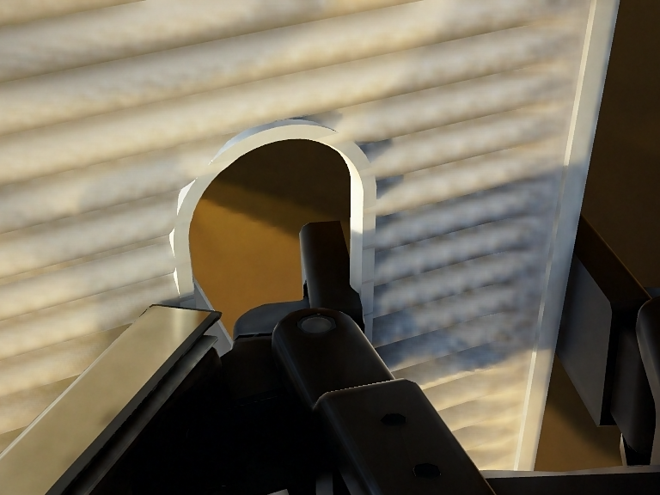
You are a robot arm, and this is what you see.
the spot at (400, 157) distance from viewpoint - 128 mm
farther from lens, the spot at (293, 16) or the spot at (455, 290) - The spot at (455, 290)
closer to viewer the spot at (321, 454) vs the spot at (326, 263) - The spot at (321, 454)
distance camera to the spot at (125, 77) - 106 mm
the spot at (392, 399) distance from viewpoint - 102 mm
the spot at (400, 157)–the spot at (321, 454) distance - 44 mm
